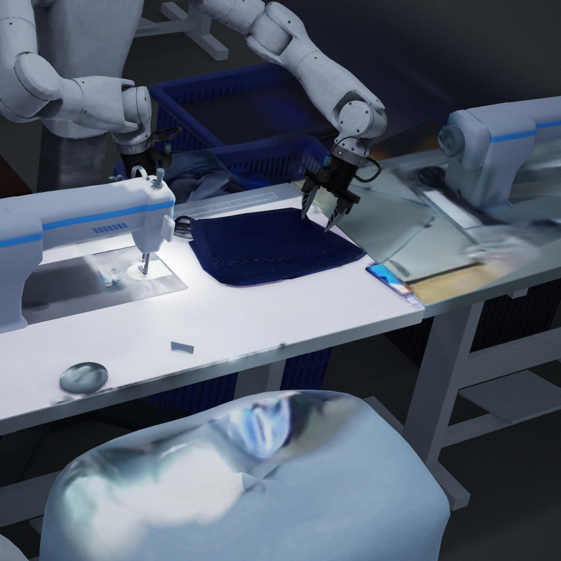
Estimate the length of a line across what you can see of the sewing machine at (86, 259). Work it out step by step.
Actual size: about 26.1 cm
Opposite edges: (69, 188), (98, 309)
Size in pixels = sqrt((98 - 69)^2 + (309 - 188)^2) = 124 px
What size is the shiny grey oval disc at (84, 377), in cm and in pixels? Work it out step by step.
Actual size: about 9.7 cm
Opposite edges: (59, 382), (108, 373)
Size in pixels = sqrt((108 - 59)^2 + (382 - 373)^2) = 50 px
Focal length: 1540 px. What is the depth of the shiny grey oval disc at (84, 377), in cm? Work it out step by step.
Distance = focal length * actual size / size in pixels = 1540 * 9.7 / 50 = 298.8 cm
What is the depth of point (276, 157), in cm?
415.1
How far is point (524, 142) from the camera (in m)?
3.683
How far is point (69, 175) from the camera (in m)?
3.454
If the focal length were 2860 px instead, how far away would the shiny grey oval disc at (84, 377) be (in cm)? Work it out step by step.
Distance = focal length * actual size / size in pixels = 2860 * 9.7 / 50 = 554.8 cm
